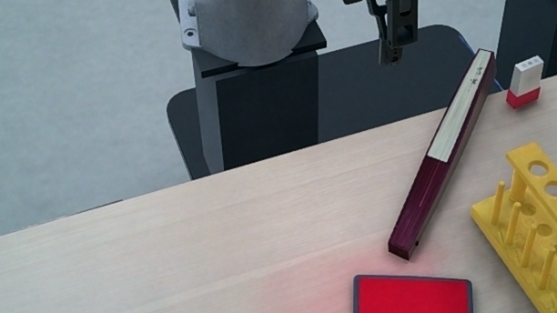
farther one between the dark red folding fan near (444,166) and point (414,103): point (414,103)
viewer distance to point (354,255) (centimetres): 118
depth reading for point (277,176) (centimetres): 125
lens-to-point (136,206) distance (centimetres): 123
point (376,286) depth (from camera) (centimetres): 114
point (277,176) to the dark red folding fan near (444,166) straight line (centimetres): 20
point (414,103) ↔ point (136,206) distance (centimetres): 93
